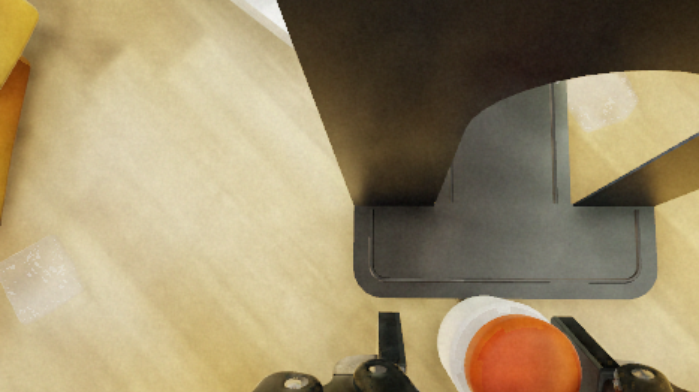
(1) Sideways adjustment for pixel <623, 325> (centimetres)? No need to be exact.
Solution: Roughly 6 centimetres right.
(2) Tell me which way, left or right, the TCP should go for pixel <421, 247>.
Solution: Left, judging by the image.
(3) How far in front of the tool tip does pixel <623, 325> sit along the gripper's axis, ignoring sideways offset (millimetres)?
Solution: I'd say 21 millimetres.
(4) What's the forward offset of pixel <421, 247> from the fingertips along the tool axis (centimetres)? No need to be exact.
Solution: 3 centimetres along the approach axis.
